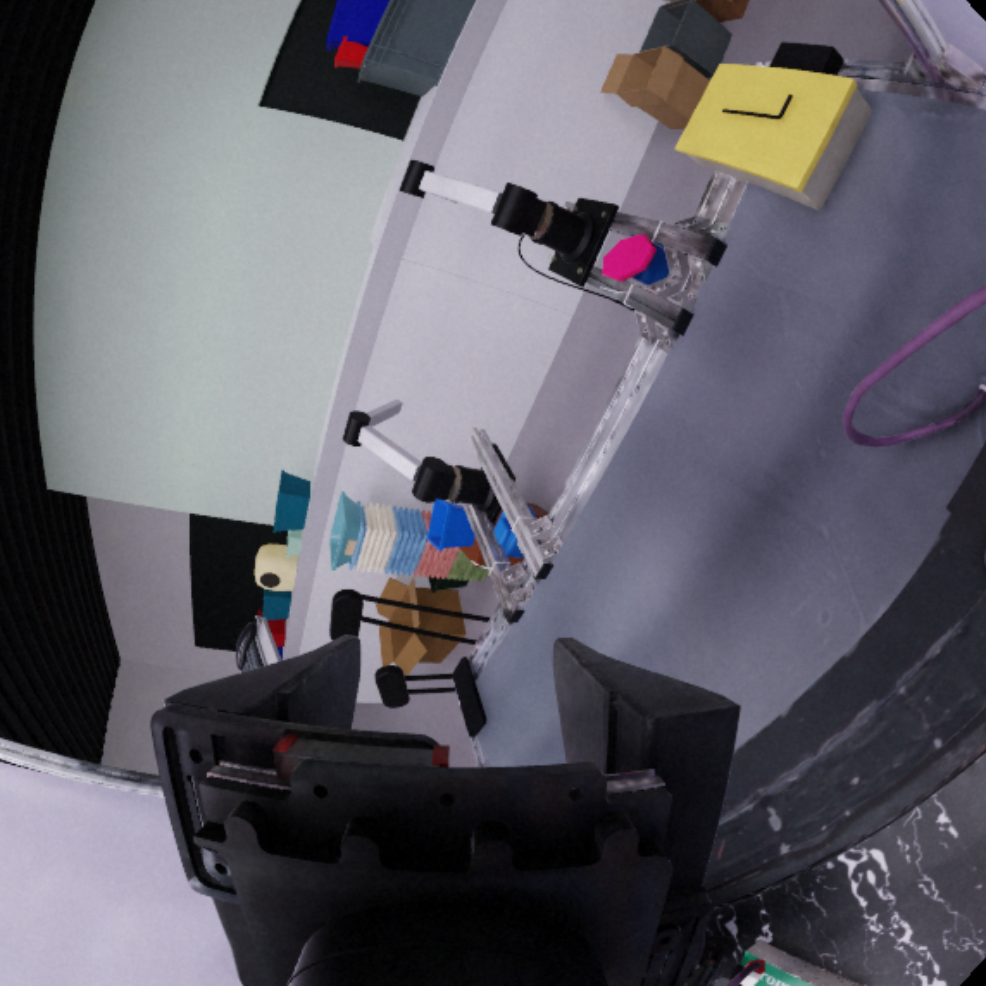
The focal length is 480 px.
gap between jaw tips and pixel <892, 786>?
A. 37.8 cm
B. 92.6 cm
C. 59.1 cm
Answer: A
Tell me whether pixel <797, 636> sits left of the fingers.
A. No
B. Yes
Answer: A
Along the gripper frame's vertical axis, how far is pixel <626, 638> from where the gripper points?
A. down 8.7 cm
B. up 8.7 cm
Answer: A
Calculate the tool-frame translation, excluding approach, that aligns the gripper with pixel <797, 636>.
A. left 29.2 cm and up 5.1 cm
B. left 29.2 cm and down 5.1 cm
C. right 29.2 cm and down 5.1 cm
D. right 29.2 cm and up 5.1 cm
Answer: C
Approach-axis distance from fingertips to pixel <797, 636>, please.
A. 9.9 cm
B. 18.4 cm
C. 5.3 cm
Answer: B
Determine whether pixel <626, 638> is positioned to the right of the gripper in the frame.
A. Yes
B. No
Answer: A
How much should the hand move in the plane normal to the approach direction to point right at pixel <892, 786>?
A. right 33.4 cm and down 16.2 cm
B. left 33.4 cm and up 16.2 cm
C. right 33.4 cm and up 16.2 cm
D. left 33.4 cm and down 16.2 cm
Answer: A
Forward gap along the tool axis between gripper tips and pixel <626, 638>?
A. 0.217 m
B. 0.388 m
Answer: B
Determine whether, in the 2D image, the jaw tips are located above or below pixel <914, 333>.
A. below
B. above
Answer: A
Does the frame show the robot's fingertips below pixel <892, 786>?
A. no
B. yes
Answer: A
